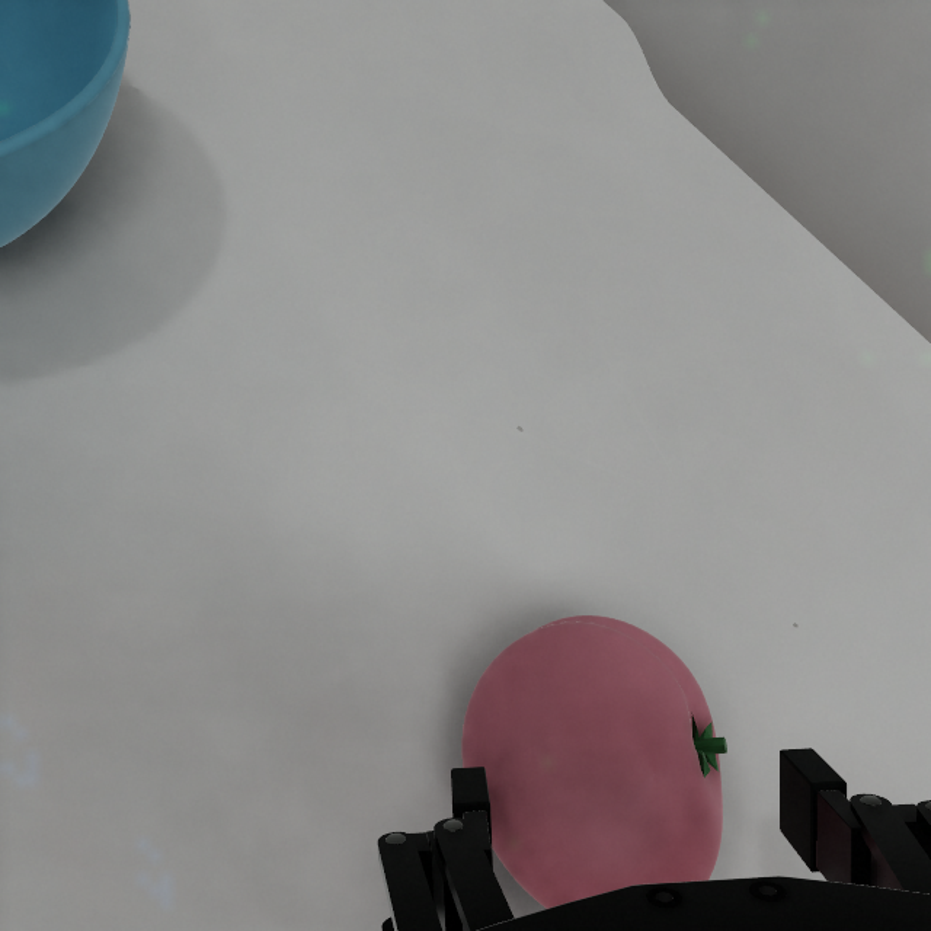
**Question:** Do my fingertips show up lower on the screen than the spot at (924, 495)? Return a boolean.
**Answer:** True

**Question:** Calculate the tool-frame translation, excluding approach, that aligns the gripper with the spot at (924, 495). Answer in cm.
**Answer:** Right: 13.0 cm, up: 4.2 cm

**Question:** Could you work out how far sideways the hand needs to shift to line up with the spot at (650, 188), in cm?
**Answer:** Right: 5.1 cm

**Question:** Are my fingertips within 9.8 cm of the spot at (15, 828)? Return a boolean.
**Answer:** False

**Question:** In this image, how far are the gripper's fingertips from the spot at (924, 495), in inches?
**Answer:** About 7.7 in

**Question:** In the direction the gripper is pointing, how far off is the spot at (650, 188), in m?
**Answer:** About 0.215 m

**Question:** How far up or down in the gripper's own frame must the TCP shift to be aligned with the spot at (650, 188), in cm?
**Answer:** Up: 15.8 cm

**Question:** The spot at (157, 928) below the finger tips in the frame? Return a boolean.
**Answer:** True

